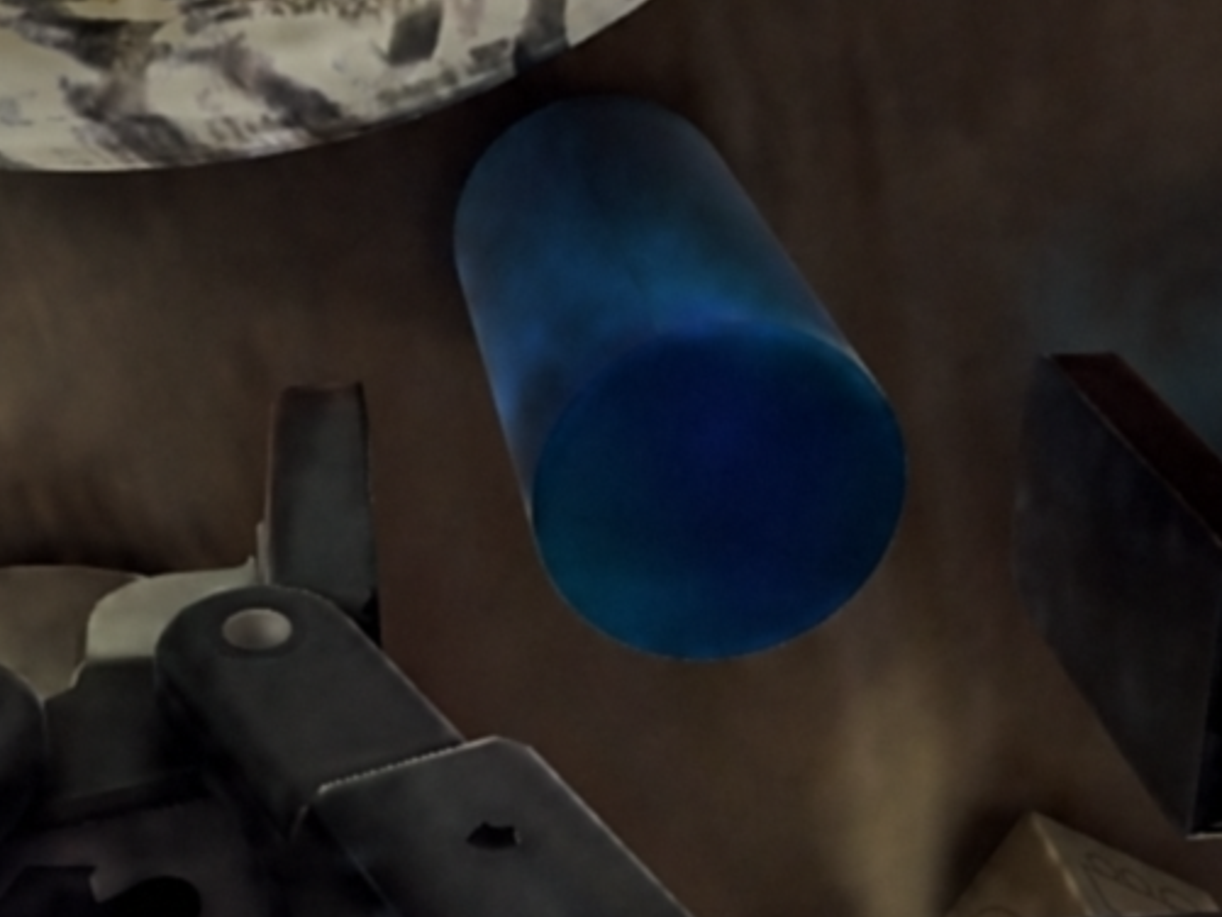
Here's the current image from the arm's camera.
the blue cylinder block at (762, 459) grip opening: 2.9 centimeters
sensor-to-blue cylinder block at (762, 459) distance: 16.0 centimeters
